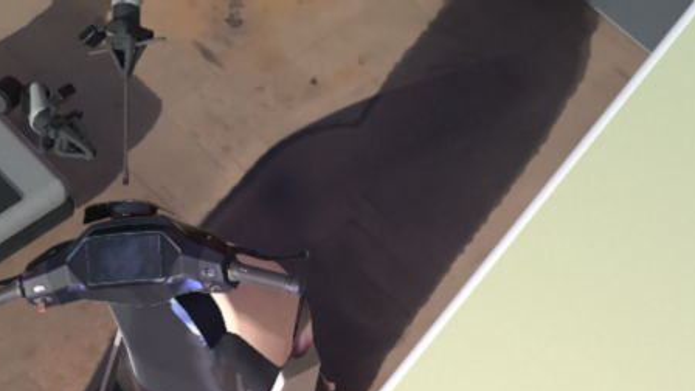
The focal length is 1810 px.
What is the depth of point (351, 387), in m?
4.59
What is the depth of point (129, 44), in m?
3.59
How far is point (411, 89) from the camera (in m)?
5.15
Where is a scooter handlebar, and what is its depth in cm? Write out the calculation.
Position in the image: (123, 247)
Edge pixels: (127, 217), (134, 305)
Span in pixels = √((134 − 127)² + (305 − 217)²) = 88 px
Physical span ≈ 17.7 cm
Distance from the camera = focal length × physical span / span in pixels = 1810 × 17.7 / 88 = 364.1 cm
